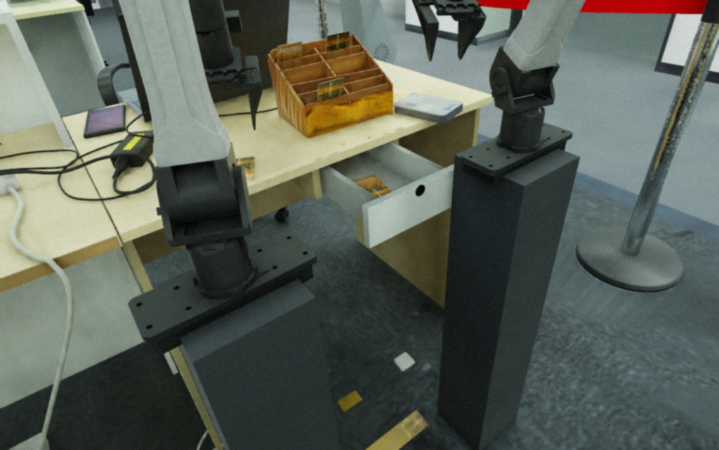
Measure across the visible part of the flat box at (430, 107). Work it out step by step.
Real size ~ 13.2 cm
Edges: (396, 101), (458, 113)
Apparent size = sqrt((458 - 396)**2 + (113 - 101)**2) = 63 px
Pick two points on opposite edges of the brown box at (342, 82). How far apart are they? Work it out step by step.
Real size ~ 23.4 cm
Edges: (275, 96), (386, 74)
Apparent size = sqrt((386 - 275)**2 + (96 - 74)**2) = 113 px
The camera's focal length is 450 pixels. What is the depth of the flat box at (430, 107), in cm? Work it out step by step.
Distance = focal length * real size / apparent size = 450 * 13.2 / 63 = 94.3 cm
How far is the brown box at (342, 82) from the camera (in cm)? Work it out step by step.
Distance = focal length * real size / apparent size = 450 * 23.4 / 113 = 93.2 cm
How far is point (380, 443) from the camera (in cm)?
112.7
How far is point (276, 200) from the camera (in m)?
1.437
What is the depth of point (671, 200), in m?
1.927
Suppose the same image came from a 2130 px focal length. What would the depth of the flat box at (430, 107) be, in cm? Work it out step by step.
Distance = focal length * real size / apparent size = 2130 * 13.2 / 63 = 446.3 cm
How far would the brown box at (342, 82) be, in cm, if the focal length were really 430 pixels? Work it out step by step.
Distance = focal length * real size / apparent size = 430 * 23.4 / 113 = 89.0 cm
